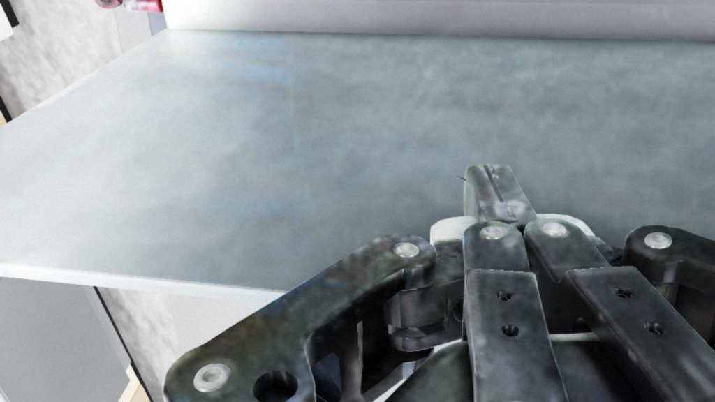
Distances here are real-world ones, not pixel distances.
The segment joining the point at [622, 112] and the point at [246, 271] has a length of 16.9 cm.
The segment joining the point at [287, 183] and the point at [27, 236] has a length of 7.9 cm.
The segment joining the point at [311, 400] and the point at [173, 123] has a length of 19.1 cm.
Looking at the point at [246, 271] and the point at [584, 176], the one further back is the point at [584, 176].
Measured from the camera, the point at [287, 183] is 21.0 cm away.
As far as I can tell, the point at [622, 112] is 25.4 cm from the camera.
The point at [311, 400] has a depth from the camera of 8.9 cm.
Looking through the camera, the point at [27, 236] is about 18.6 cm away.
